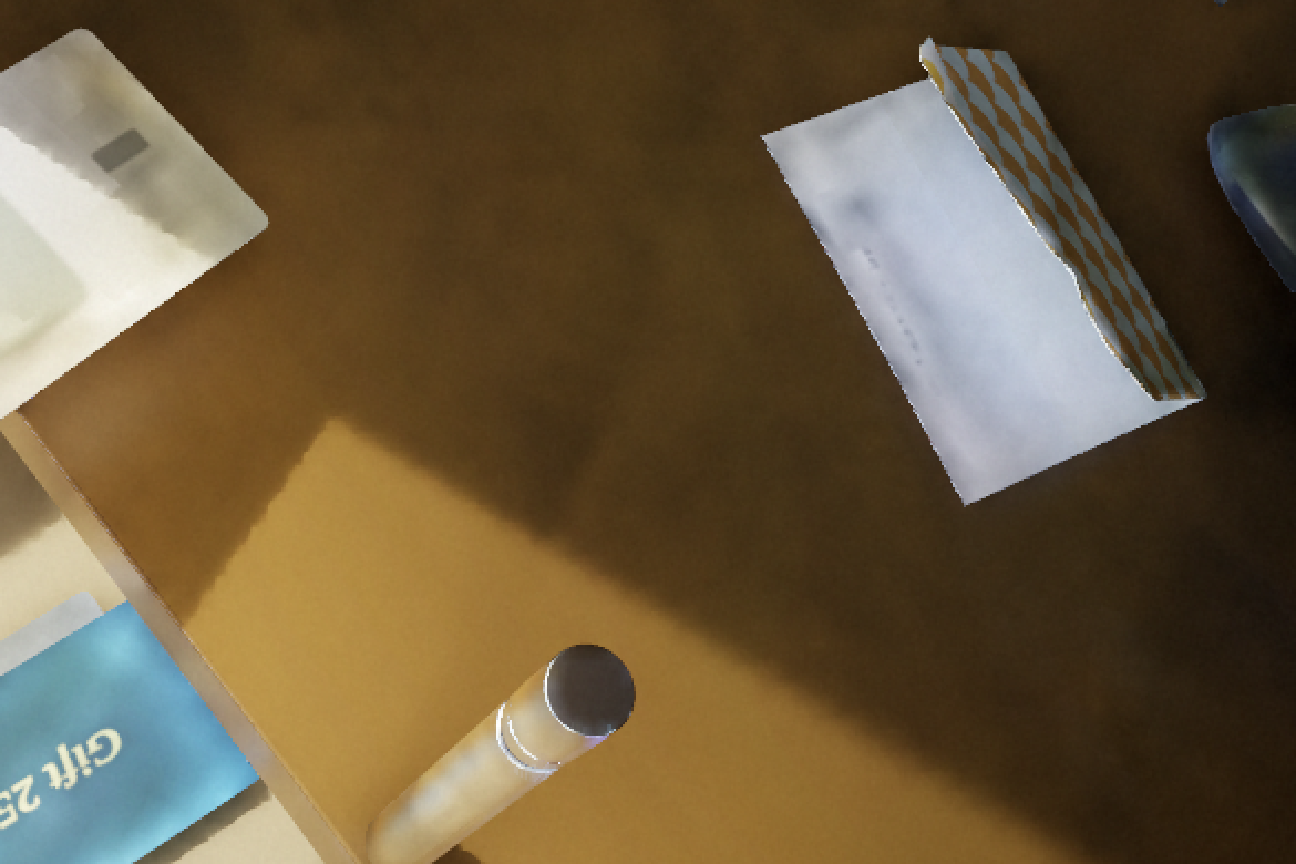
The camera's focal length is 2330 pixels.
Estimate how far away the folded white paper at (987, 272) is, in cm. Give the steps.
Physical span ≈ 9.2 cm
Endpoints: (888, 91), (1085, 449)
Span in the image = √((1085 - 888)² + (449 - 91)²) = 409 px
Distance from the camera = focal length · physical span / span in the image = 2330 · 9.2 / 409 = 52.4 cm
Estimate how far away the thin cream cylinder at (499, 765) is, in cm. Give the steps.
Physical span ≈ 1.3 cm
Endpoints: (471, 728), (522, 796)
Span in the image = √((522 - 471)² + (796 - 728)²) = 85 px
Distance from the camera = focal length · physical span / span in the image = 2330 · 1.3 / 85 = 35.6 cm
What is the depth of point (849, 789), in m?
0.46
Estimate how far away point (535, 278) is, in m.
0.49
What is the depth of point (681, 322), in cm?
49.5
